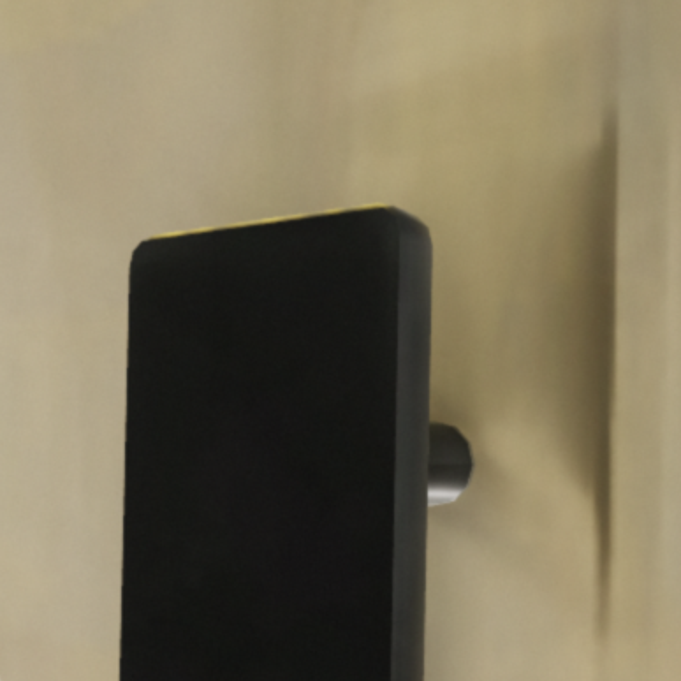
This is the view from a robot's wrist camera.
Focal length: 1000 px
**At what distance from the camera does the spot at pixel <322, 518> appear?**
3.2 inches.

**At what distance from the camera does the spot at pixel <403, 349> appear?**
3.1 inches.

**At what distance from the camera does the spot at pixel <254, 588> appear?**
3.3 inches.

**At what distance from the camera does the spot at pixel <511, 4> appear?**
4.6 inches.

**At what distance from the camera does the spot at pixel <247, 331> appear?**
3.4 inches.

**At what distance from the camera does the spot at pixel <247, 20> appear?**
5.3 inches.

